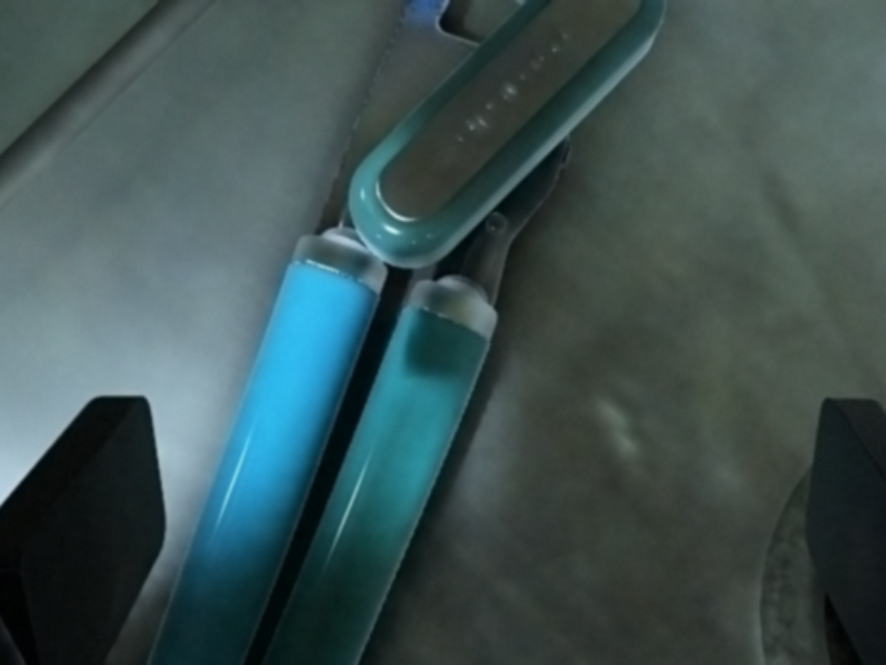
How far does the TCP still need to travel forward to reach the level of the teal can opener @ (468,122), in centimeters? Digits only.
9.1
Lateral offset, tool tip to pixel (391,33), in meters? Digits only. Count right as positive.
-0.027
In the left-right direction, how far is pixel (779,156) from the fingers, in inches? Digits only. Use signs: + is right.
3.0
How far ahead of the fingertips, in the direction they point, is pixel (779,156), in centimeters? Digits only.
14.2
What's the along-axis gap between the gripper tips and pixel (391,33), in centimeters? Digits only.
15.5
